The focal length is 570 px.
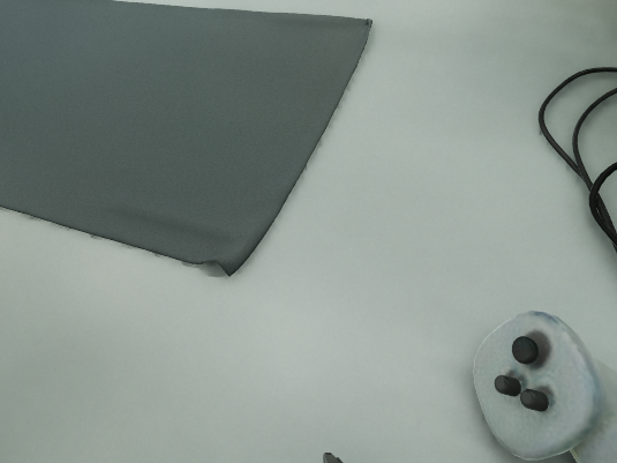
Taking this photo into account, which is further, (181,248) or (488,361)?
(181,248)

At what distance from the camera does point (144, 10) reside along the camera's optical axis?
2.127 feet

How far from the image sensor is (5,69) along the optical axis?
584mm

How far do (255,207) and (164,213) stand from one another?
0.069 metres

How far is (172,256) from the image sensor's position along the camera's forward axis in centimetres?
39.5

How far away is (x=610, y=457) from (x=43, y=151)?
44.6 centimetres

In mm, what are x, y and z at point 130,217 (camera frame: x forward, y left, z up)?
(420, 136, 11)

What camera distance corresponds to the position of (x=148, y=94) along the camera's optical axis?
52.9 centimetres

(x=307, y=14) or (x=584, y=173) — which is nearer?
(x=584, y=173)

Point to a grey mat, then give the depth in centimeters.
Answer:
(64,121), 50.9 centimeters

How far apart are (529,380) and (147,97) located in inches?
15.55

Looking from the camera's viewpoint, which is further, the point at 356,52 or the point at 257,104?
the point at 356,52

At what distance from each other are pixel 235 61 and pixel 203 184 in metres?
0.176

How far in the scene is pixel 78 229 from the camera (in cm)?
41.6

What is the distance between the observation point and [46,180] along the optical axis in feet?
1.493

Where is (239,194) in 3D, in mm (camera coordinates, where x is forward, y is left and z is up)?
(431, 54, 29)

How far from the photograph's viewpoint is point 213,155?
462 mm

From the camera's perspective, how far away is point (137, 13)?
646 millimetres
